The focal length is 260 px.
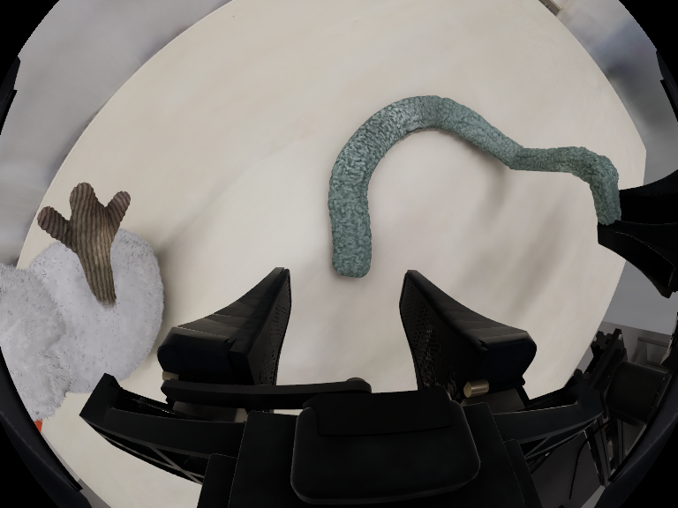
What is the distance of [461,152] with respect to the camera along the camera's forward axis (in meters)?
0.23

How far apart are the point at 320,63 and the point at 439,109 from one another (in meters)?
0.13

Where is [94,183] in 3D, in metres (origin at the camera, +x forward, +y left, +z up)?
(0.197, 0.281, 0.082)

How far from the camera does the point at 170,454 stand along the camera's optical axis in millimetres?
39

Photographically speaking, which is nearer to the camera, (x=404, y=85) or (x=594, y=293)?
(x=404, y=85)

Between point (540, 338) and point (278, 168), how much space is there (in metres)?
0.34

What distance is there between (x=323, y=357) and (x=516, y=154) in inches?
10.04

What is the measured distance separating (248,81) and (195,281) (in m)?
0.20

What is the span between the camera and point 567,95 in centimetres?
24.9

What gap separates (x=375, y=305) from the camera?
0.22 metres

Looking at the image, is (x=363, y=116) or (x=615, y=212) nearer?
(x=615, y=212)

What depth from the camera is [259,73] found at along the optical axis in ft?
0.70

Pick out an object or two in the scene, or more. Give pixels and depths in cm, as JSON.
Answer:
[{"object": "green scarf", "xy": [351, 209], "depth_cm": 20.0}]

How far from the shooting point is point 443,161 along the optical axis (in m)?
0.23

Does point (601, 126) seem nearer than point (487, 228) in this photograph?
No

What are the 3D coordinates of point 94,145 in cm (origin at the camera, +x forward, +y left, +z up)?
(19.6, 29.8, 13.3)

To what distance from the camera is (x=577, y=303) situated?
0.24m

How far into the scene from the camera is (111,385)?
0.172 feet
